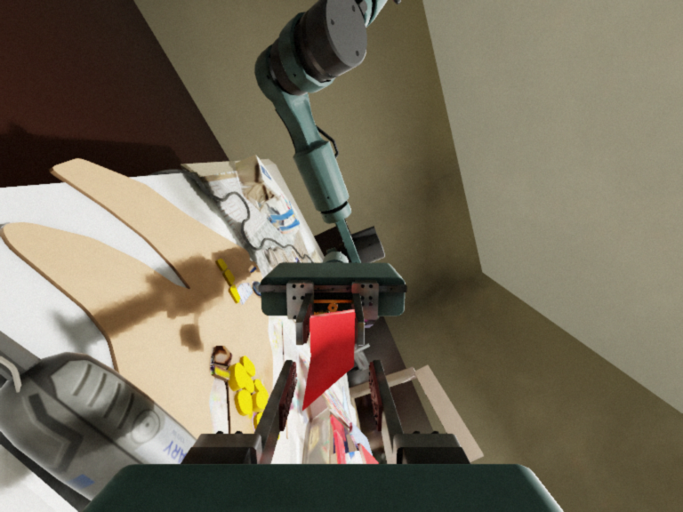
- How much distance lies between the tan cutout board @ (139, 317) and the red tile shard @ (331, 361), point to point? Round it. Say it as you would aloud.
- seventeen centimetres
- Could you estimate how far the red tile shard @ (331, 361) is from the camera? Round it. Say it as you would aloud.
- eighteen centimetres
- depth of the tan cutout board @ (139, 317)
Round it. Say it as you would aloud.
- twenty-one centimetres
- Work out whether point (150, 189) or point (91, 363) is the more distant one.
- point (150, 189)
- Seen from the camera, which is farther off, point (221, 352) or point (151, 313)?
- point (221, 352)
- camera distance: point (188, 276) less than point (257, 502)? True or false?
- false
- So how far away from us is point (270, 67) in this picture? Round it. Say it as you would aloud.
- thirty-two centimetres
